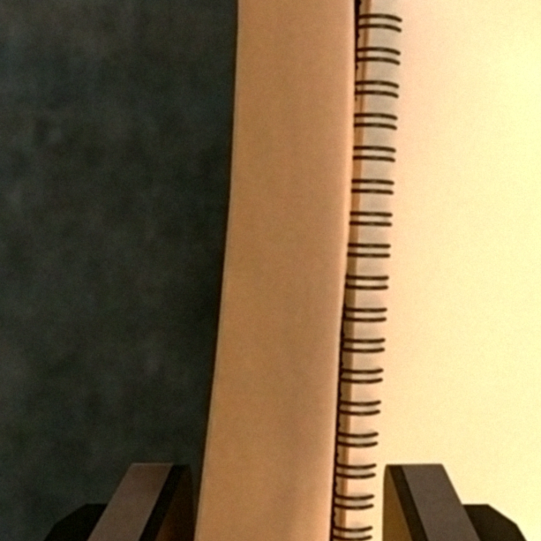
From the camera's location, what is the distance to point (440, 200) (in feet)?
0.689

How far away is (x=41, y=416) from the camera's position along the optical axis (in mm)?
204

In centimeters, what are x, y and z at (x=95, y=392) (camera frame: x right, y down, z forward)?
(-4.4, 3.1, 20.7)

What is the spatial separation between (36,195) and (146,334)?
1.72 inches

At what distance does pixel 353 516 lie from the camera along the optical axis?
211mm

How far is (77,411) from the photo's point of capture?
0.675 feet

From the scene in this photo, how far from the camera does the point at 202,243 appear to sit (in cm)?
21.0

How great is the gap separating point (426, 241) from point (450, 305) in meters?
0.018

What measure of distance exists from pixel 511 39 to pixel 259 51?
0.149m

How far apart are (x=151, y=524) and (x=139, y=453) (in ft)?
0.430

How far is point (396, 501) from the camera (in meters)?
0.089

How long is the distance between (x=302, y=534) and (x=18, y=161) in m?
0.127

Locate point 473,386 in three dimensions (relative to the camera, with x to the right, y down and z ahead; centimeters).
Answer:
(5.4, 3.1, 21.2)

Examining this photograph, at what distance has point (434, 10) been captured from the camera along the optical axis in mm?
206

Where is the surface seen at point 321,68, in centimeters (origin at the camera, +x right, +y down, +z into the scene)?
(0.6, -2.5, 10.1)

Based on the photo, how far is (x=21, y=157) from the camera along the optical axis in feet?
0.654

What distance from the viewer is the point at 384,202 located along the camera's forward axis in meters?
0.210
